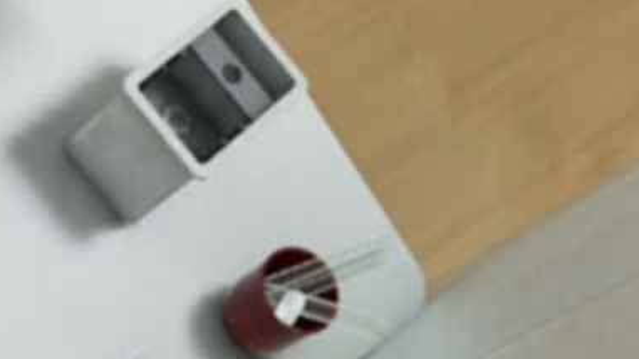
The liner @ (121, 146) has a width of 11 cm.
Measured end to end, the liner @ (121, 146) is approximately 21 cm.
